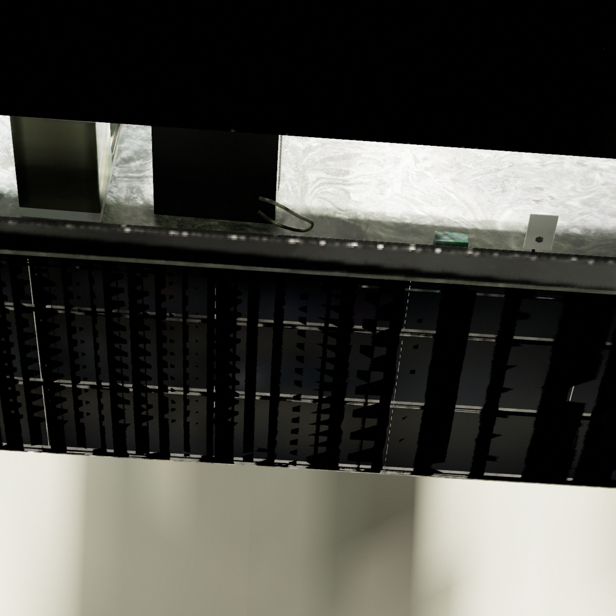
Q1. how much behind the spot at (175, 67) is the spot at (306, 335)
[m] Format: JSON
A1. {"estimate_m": 0.65}

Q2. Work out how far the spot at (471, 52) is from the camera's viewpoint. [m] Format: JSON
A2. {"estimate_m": 3.36}

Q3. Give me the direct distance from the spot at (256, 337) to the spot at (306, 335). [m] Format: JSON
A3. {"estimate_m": 0.13}

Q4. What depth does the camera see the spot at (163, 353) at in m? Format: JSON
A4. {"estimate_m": 4.15}

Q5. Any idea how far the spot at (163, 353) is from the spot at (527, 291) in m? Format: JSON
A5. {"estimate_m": 1.00}

